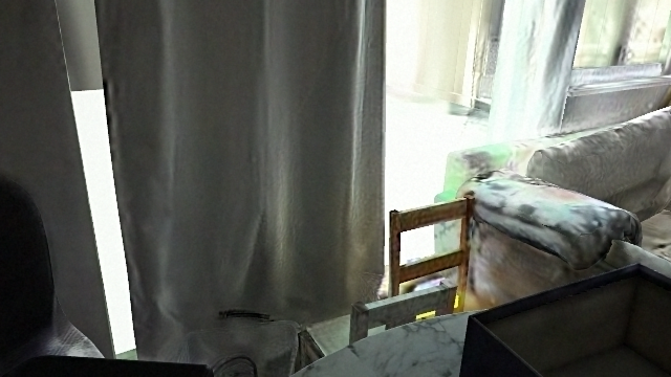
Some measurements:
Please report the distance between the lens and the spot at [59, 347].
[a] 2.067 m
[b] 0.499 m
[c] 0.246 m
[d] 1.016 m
[d]
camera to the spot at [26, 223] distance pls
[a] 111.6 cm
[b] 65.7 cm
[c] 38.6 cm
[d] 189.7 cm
[a]
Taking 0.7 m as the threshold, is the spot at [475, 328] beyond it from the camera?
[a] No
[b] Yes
[a]
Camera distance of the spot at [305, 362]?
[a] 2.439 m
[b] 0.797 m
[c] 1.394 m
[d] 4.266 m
[c]
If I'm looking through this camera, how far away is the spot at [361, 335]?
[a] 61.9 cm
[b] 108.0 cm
[b]
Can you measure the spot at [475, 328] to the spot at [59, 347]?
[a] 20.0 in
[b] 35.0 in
[b]
